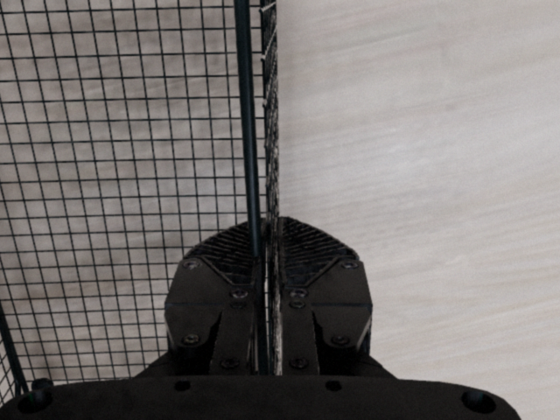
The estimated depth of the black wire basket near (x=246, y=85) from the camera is 14 cm.
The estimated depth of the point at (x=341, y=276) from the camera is 15 cm.
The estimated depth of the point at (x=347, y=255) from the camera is 17 cm.
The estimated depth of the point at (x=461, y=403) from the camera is 8 cm.
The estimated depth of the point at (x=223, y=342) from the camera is 11 cm.
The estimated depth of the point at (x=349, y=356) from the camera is 11 cm.
